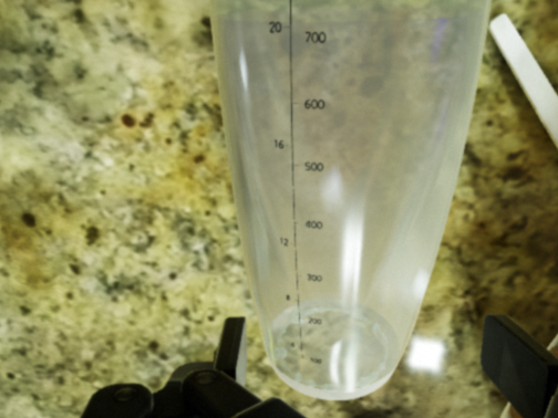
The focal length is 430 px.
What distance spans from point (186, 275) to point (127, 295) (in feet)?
0.14

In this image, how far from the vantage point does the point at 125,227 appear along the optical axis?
0.25 meters

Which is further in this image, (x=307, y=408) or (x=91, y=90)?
(x=307, y=408)

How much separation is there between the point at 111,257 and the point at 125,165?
0.06 metres

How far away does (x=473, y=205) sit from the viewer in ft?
0.75

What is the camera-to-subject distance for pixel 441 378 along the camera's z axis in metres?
0.28

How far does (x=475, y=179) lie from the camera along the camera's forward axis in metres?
0.22

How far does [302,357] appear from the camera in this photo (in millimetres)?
177

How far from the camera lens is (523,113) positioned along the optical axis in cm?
20.9

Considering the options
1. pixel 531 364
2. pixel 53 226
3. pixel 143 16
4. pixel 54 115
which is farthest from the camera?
pixel 53 226

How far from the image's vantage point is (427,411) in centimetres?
28.7

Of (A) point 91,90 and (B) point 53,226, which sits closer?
(A) point 91,90

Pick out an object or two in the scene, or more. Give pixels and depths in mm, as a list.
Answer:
- clear cup (384,87): 119 mm

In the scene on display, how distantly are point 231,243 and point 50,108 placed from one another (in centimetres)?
11.7

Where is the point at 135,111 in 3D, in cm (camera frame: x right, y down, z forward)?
(-7.3, -4.9, 22.1)

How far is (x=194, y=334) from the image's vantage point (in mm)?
274

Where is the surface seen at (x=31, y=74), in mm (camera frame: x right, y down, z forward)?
(-122, -66, 218)

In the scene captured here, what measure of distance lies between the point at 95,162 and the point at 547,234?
0.25m
